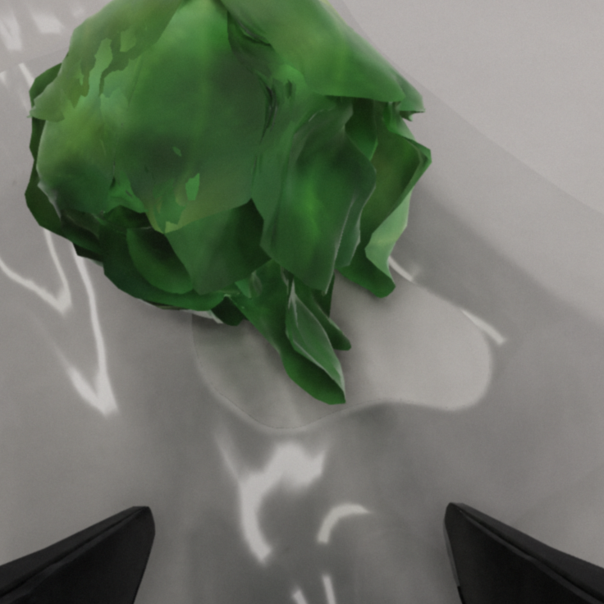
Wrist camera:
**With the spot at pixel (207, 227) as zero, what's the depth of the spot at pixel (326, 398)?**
approx. 27 mm

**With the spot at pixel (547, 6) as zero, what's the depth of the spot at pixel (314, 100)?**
approx. -165 mm

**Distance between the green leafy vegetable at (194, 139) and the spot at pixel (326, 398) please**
approx. 81 mm

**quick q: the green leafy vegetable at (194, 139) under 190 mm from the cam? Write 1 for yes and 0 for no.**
1

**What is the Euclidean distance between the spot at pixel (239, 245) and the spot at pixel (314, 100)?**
approx. 40 mm

